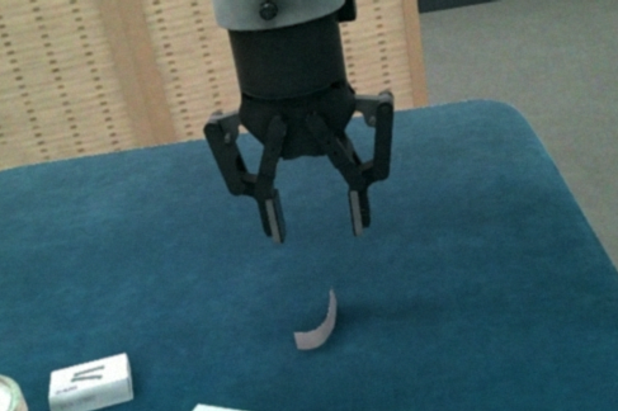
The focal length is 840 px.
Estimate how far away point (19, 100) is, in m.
1.401
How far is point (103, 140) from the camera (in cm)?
145.8
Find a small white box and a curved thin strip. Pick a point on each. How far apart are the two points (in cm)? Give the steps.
Small white box: pixel (104, 388), depth ≈ 61.6 cm
Curved thin strip: pixel (311, 343), depth ≈ 63.0 cm
Difference across the image ≈ 15.5 cm
Depth difference = 63.0 - 61.6 = 1.4 cm
Straight-line distance = sqrt(difference across the image^2 + depth difference^2) = sqrt(15.5^2 + 1.4^2) = 15.6 cm
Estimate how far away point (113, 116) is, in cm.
144.3
